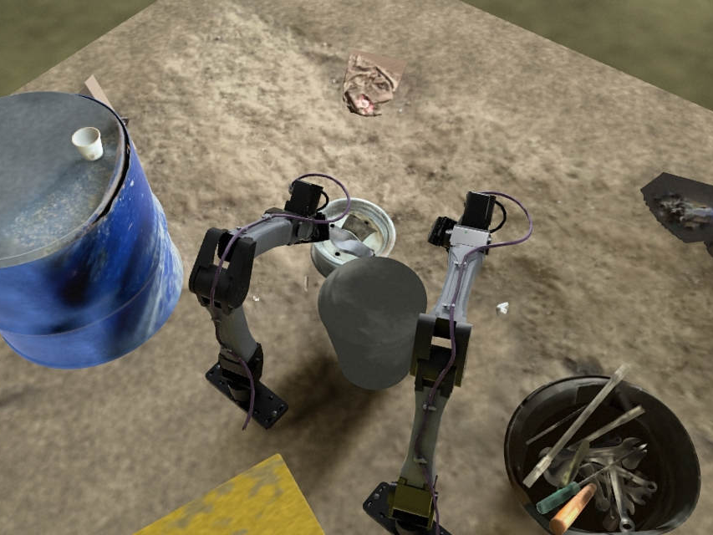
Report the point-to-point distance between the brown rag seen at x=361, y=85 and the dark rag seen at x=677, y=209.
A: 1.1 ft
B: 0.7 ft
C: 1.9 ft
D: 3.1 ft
D

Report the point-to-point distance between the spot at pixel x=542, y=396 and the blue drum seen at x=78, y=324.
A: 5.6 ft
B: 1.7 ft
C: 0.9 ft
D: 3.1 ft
D

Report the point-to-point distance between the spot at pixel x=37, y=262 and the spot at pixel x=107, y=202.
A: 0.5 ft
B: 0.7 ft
A

